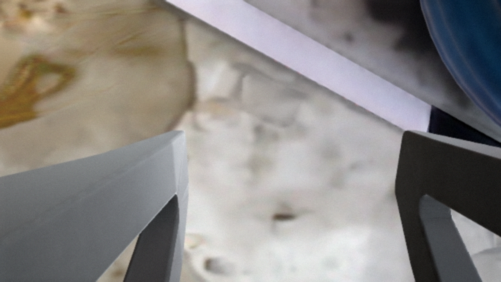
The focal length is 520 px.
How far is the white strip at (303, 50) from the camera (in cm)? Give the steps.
Physical size ≈ 1.8 cm
Endpoints: (292, 70), (310, 38)
Size in the image = √((310 - 292)² + (70 - 38)²) = 37 px
Distance from the camera = focal length · physical size / size in the image = 520 · 1.8 / 37 = 25.3 cm
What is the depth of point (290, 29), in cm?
24.9
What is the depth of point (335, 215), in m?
0.249
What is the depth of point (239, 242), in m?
0.247
